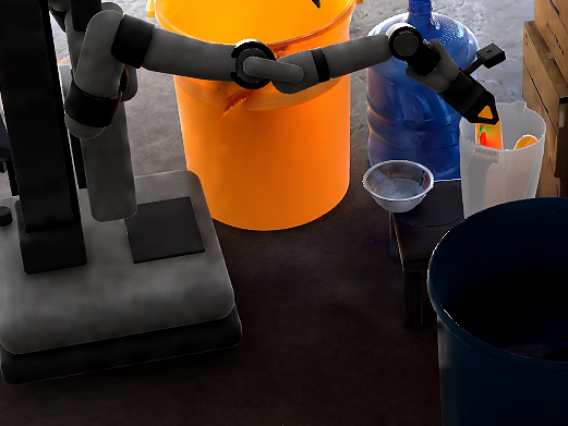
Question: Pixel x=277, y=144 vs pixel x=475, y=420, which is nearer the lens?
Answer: Of the two, pixel x=277, y=144 and pixel x=475, y=420, the one nearest the camera is pixel x=475, y=420.

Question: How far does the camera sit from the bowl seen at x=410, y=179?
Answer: Along the camera's viewing axis, the bowl seen at x=410, y=179 is 3.39 m out.

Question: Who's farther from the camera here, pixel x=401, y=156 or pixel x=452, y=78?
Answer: Depth comparison of pixel x=401, y=156 and pixel x=452, y=78: the farther is pixel x=401, y=156.

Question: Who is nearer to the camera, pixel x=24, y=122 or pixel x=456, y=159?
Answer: Weighing pixel x=24, y=122 against pixel x=456, y=159 for camera distance, the nearer is pixel x=24, y=122.

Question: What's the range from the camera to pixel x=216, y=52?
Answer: The distance between the lens and pixel x=216, y=52 is 2.86 m.

